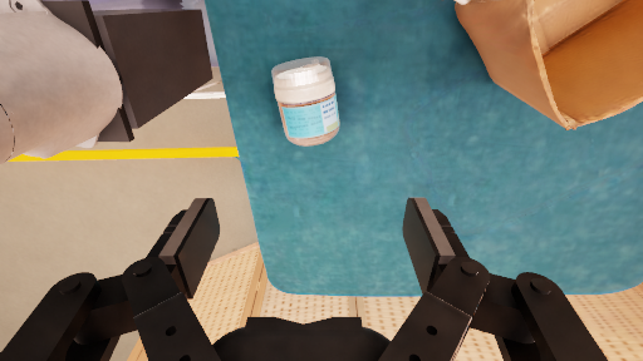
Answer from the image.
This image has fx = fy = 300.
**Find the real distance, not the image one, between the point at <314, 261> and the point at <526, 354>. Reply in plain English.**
Roughly 47.3 cm.

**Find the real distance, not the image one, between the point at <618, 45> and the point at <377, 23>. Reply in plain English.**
Roughly 23.7 cm.

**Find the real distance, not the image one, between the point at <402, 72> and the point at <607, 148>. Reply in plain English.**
Roughly 31.7 cm.

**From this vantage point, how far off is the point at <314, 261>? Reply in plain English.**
Its depth is about 54.9 cm.

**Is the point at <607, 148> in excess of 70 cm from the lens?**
No

